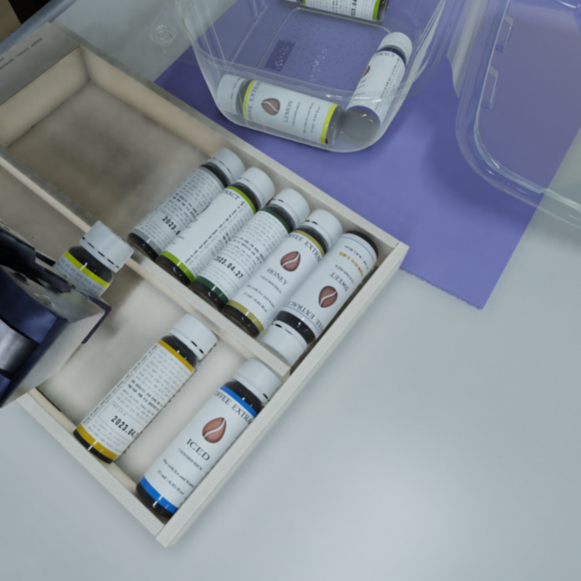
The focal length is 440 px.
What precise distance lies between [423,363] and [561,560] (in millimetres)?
103

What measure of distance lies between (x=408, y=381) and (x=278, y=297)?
80mm

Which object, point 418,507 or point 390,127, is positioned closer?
point 418,507

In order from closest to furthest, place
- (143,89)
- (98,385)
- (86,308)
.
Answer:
(86,308)
(98,385)
(143,89)

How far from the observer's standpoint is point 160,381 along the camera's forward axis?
20.1 centimetres

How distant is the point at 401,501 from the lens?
0.665ft

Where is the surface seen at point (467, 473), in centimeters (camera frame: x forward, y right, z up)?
(20.9, 8.3, -8.7)

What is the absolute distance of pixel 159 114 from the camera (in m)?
0.291

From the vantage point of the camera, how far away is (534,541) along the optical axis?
0.644 ft

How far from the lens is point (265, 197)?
255 millimetres

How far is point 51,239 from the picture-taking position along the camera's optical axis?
0.853 feet

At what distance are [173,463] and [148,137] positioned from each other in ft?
0.690

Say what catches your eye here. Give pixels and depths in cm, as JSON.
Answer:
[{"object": "white bottle", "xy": [366, 4], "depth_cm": 32.7}]

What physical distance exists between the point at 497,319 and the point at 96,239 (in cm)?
20.6

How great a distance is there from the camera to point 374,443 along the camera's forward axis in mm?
214

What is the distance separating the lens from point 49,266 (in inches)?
6.18

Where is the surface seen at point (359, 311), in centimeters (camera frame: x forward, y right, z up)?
(21.5, 3.3, -1.1)

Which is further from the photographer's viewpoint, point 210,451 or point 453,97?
point 453,97
